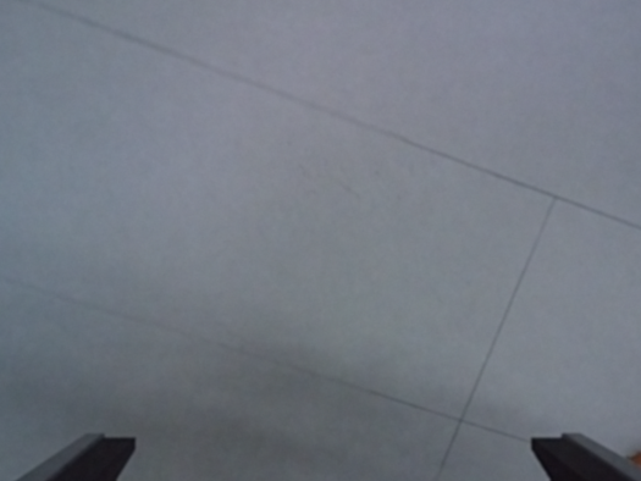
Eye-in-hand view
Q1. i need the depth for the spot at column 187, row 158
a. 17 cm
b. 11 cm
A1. a. 17 cm

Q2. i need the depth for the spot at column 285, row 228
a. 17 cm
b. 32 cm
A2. a. 17 cm

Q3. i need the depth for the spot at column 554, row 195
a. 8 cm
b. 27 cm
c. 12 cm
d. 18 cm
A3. d. 18 cm

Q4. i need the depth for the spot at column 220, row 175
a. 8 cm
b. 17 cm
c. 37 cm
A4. b. 17 cm

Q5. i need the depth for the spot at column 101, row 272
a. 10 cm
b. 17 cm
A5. b. 17 cm

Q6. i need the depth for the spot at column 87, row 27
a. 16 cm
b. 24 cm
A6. a. 16 cm

